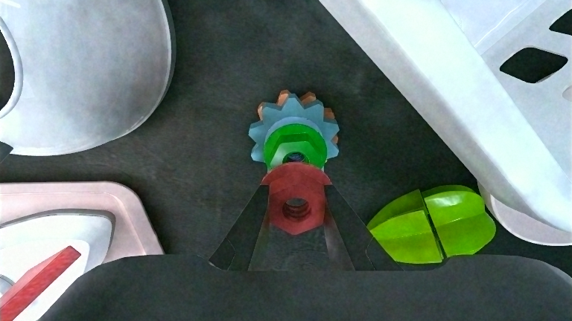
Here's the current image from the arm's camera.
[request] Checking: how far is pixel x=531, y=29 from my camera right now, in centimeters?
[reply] 15.3 centimeters
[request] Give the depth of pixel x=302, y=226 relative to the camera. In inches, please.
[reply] 5.3 inches
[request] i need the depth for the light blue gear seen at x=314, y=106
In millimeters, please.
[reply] 171 millimeters
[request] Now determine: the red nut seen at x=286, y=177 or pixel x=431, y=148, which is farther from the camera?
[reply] Pixel x=431, y=148
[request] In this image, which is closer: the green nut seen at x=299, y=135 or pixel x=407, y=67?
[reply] Pixel x=407, y=67
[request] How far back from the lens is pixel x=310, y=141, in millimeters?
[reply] 156 millimeters
